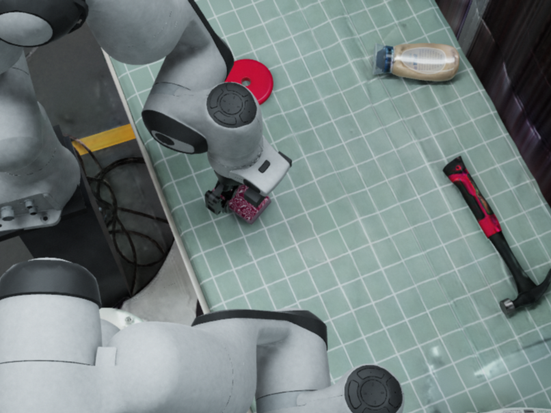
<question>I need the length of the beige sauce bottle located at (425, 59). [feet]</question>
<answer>0.5</answer>
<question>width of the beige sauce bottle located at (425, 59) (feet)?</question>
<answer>0.2</answer>
